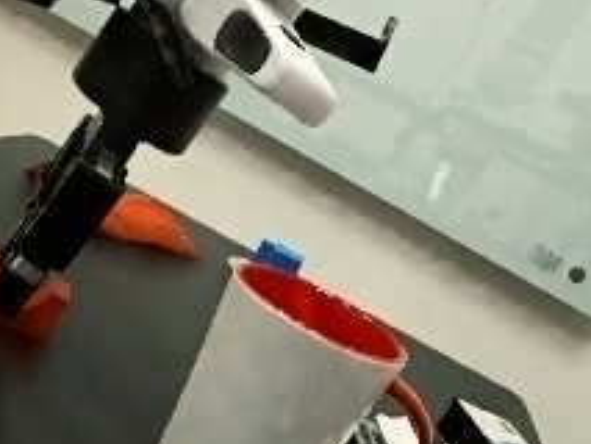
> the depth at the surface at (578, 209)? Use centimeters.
138
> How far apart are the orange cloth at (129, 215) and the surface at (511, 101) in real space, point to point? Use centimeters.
73
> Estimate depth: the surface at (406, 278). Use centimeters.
150
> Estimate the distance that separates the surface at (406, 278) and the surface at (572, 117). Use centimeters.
33
